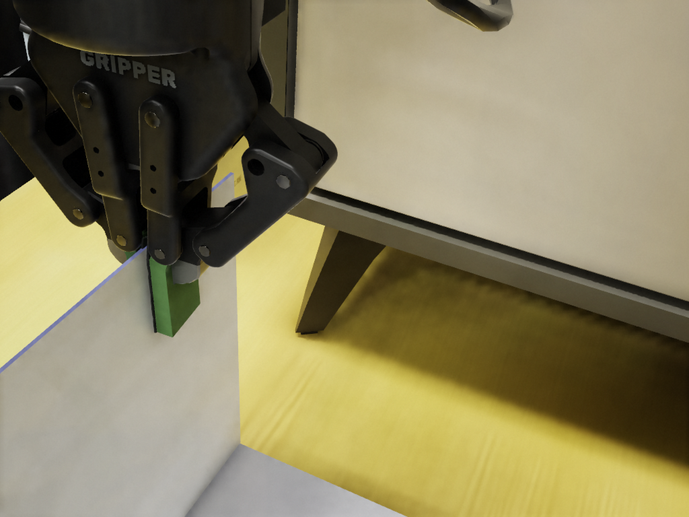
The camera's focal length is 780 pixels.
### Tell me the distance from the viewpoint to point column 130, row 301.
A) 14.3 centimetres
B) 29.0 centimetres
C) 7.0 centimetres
B

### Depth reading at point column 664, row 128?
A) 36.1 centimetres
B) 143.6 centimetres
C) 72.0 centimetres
A

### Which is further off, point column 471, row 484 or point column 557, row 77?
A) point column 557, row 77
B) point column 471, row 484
B

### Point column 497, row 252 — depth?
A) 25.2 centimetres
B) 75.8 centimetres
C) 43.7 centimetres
C

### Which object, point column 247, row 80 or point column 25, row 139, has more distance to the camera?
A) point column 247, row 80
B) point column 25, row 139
B

